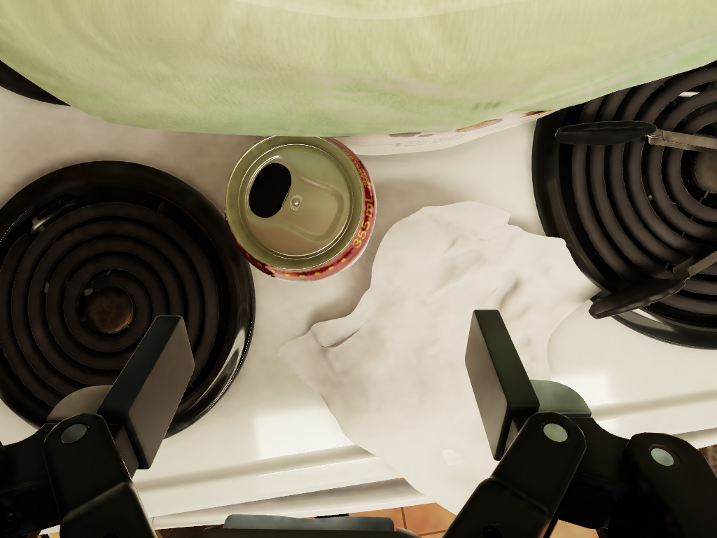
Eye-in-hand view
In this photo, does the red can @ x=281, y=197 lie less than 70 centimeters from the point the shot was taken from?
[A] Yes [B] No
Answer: A
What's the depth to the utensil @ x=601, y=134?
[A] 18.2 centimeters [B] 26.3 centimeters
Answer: B
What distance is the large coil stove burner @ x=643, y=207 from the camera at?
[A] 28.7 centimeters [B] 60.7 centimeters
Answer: A
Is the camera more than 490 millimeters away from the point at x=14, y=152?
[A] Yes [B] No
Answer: B
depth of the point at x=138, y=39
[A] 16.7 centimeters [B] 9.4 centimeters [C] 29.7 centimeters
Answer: B
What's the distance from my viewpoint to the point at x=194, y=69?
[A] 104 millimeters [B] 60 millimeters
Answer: A
